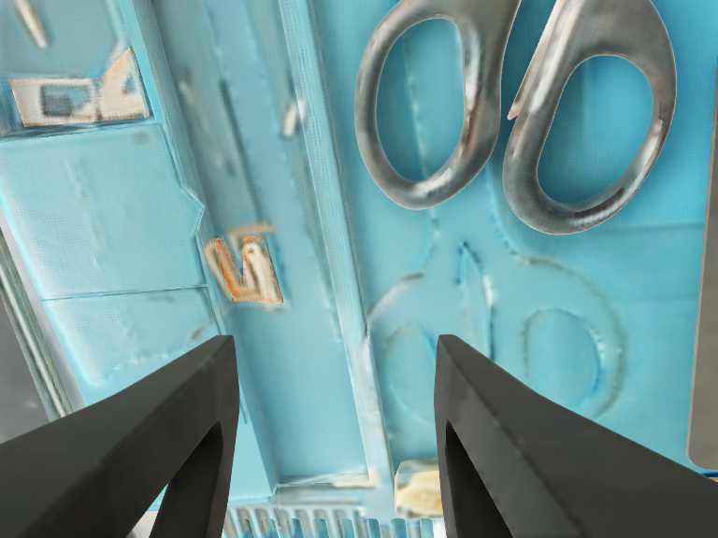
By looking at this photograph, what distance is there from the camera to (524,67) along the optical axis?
148 millimetres

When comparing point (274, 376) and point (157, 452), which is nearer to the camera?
point (157, 452)

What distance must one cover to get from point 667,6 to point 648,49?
12 mm

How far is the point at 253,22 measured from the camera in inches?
5.96

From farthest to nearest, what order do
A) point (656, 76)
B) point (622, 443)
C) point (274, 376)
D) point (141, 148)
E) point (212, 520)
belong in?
point (274, 376) → point (141, 148) → point (656, 76) → point (212, 520) → point (622, 443)

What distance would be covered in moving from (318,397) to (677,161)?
114 millimetres

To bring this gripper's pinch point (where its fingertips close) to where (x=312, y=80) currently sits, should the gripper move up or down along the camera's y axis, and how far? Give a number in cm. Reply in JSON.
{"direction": "up", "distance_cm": 5.8}

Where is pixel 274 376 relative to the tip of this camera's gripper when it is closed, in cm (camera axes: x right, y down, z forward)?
(-2.1, 1.5, 8.6)

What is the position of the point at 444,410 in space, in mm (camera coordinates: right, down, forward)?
(13, 21, 101)

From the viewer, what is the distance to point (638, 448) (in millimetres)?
61

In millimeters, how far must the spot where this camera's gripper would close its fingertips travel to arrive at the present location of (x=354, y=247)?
64

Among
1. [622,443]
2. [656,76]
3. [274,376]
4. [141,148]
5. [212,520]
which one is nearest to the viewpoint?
[622,443]

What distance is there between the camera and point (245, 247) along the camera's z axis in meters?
0.177

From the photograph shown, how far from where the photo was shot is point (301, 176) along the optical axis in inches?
6.60

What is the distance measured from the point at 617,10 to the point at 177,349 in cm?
13.4

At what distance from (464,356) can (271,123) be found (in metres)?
0.089

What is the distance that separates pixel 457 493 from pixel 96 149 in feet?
0.379

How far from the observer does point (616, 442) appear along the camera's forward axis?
0.063 metres

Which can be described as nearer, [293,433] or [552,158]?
[552,158]

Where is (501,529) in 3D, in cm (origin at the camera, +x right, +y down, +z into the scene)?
(1.9, 3.5, 9.3)

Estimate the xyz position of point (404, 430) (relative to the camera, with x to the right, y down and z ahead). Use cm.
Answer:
(1.3, 4.8, 20.3)

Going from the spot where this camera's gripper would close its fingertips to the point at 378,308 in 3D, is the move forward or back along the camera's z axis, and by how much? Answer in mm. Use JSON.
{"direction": "forward", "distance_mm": 69}

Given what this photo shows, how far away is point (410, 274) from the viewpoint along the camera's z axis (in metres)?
0.177

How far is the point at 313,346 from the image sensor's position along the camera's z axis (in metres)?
0.192

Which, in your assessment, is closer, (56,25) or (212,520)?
(212,520)

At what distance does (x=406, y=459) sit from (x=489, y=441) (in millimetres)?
141

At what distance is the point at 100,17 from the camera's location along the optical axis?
151 millimetres
